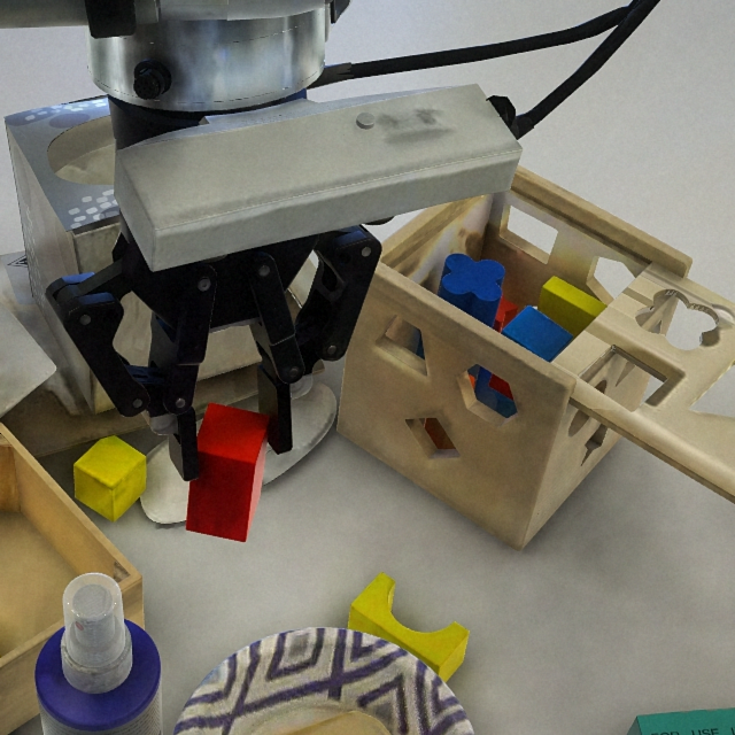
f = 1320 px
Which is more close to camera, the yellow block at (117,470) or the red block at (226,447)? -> the red block
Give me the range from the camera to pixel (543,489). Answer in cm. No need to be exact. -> 74 centimeters
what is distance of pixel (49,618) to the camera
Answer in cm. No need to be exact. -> 70 centimeters
